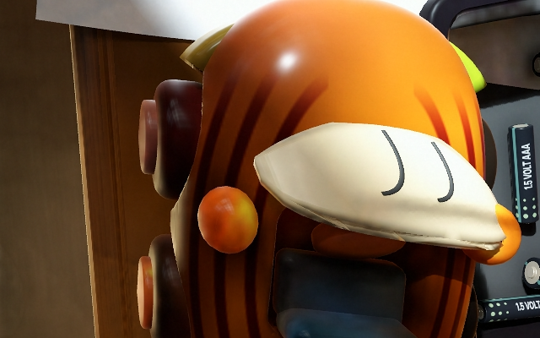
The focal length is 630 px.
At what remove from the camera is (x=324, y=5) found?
0.473 feet

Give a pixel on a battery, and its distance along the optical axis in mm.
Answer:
(526, 161), 272 mm

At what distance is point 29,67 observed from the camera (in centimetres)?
39.5

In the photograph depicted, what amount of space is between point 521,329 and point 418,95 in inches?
7.82

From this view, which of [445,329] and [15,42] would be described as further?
[15,42]

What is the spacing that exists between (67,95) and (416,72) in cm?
30.9

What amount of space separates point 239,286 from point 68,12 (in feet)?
0.43

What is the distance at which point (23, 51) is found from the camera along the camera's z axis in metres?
0.39

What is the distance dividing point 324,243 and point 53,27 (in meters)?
0.31

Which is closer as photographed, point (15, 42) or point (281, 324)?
point (281, 324)

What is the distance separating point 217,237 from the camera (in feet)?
0.44

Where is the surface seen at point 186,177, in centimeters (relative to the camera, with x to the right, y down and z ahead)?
(-2.1, 0.2, 15.5)

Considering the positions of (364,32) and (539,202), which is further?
(539,202)

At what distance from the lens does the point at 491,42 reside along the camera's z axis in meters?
0.27

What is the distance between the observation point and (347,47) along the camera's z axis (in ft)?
0.46

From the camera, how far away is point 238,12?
243mm

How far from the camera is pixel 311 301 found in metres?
0.15

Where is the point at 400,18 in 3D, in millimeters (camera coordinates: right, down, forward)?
(30, -35, 145)
